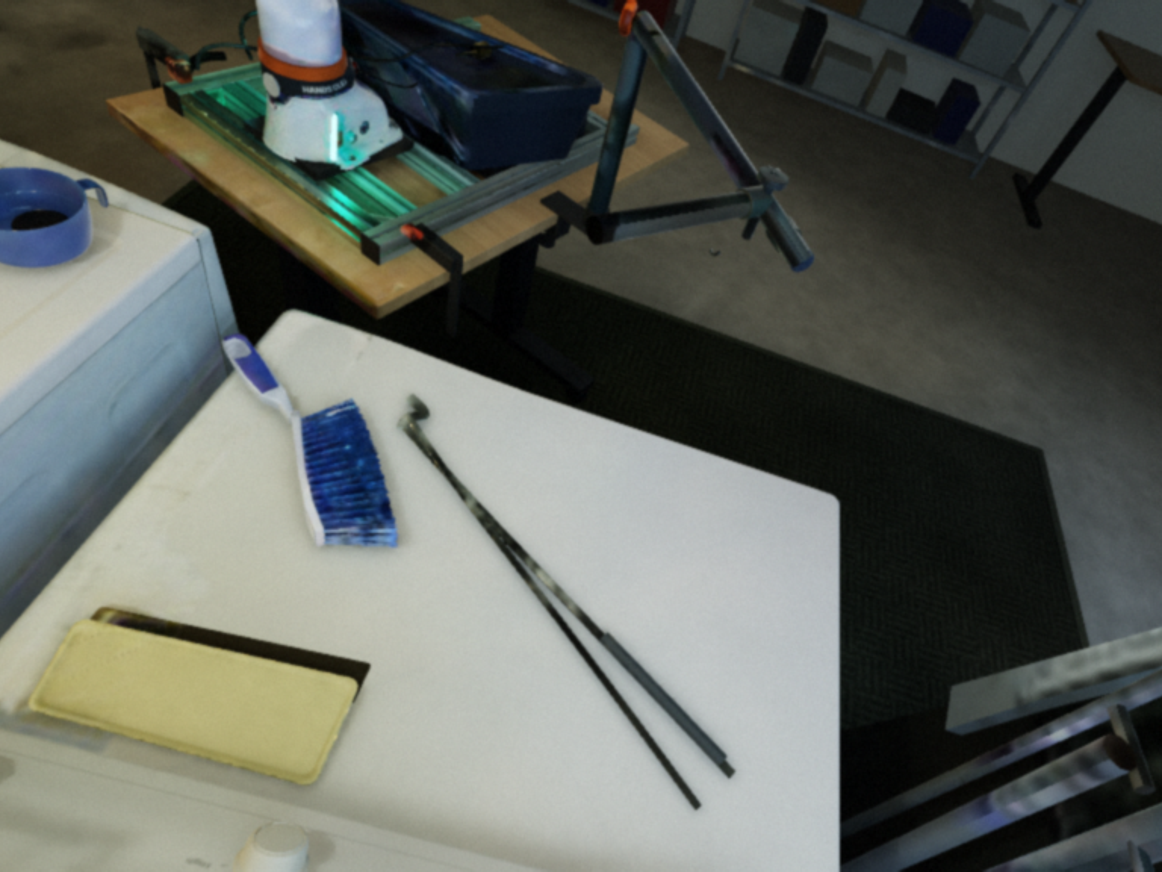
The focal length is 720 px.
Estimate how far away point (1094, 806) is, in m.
0.831
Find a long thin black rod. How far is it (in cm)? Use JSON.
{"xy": [610, 644], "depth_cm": 73.4}
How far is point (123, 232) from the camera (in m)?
0.793
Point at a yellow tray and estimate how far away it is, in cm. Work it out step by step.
Position in the image: (83, 686)
Endpoints: (53, 657), (337, 734)
Size in the image = √((337 - 53)² + (734 - 657)²) = 294 px
True size ≈ 23.5 cm
Depth = focal length × true size / size in the image = 720 × 23.5 / 294 = 57.6 cm
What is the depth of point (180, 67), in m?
1.192
